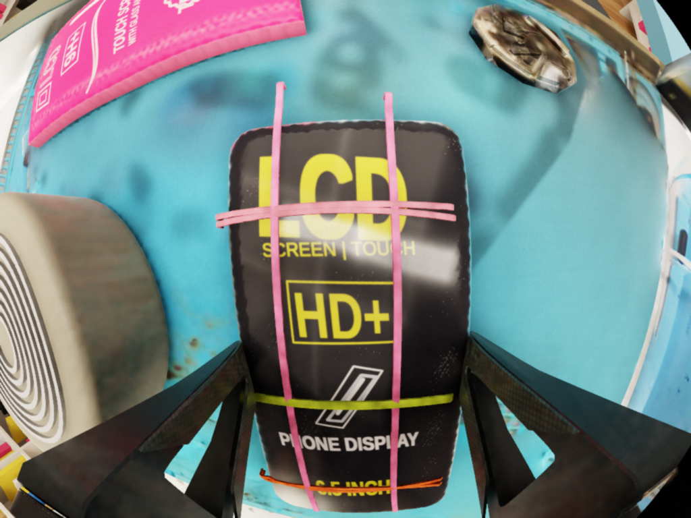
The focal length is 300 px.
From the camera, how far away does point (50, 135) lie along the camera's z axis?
107 mm

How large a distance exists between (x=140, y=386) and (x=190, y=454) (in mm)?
64

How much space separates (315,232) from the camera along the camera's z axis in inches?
3.42

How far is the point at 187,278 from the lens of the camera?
115mm

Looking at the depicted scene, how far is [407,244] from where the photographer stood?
8.7 centimetres

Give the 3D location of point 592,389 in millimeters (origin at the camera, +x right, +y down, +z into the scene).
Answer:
(132, 70, 113)

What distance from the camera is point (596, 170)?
0.10 m

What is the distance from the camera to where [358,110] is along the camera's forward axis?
10.6 centimetres

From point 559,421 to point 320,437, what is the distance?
0.257ft

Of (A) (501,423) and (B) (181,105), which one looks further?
(B) (181,105)

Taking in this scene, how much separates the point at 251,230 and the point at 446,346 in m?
0.07

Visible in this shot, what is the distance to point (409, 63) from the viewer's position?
104 millimetres

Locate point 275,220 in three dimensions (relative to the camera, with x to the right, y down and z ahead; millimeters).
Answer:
(-20, -11, 86)

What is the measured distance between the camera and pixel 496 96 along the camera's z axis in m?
0.10

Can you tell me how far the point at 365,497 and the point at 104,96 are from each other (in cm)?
22.0

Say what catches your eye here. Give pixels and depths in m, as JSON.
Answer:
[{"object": "black display box", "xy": [393, 238], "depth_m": 0.086}]

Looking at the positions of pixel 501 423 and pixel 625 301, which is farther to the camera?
pixel 625 301
